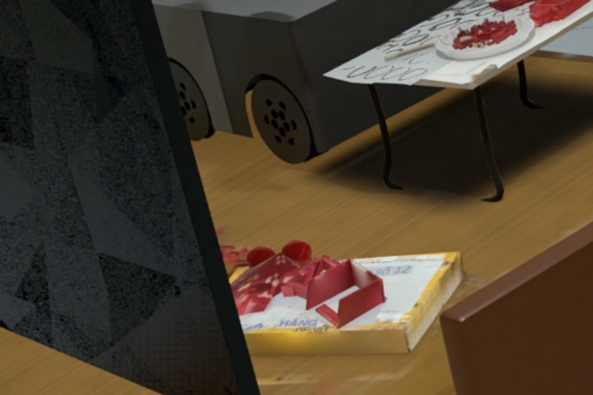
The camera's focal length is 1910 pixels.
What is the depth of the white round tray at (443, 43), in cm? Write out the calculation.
Physical size ≈ 17.8 cm
Opposite edges: (436, 49), (533, 25)
Size in pixels = sqrt((533 - 436)^2 + (49 - 25)^2) = 100 px
Depth = focal length * physical size / size in pixels = 1910 * 17.8 / 100 = 340.0 cm
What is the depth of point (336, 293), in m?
3.092
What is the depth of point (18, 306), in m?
1.959
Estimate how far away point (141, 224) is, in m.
1.665
